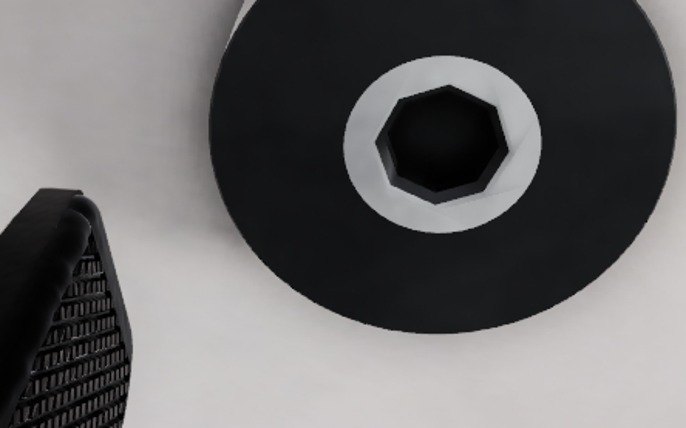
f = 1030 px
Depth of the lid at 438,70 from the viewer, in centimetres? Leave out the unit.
10.9
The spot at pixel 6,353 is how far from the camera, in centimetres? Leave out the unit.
7.1
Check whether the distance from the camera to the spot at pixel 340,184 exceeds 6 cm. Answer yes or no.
Yes.
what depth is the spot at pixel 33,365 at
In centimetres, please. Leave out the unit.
7.3
